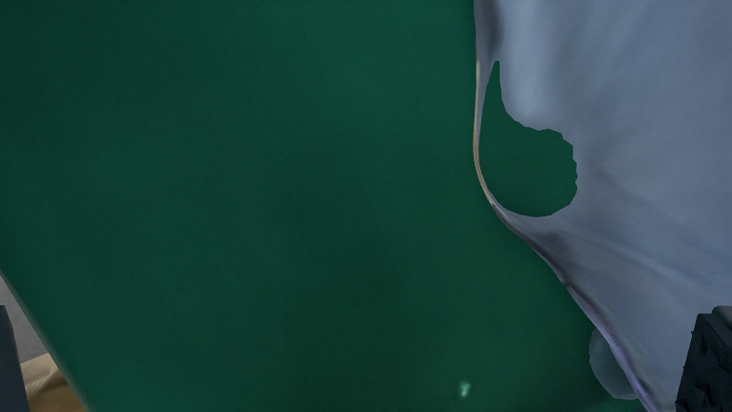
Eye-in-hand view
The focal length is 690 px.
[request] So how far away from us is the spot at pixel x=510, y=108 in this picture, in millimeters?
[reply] 202 millimeters
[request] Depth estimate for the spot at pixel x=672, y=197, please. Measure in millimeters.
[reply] 219 millimeters
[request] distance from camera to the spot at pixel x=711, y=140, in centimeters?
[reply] 21.3 centimeters
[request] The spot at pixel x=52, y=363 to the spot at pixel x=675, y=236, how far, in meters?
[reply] 0.806 meters
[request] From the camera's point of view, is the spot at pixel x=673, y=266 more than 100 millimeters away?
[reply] Yes
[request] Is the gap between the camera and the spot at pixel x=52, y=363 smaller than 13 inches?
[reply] No
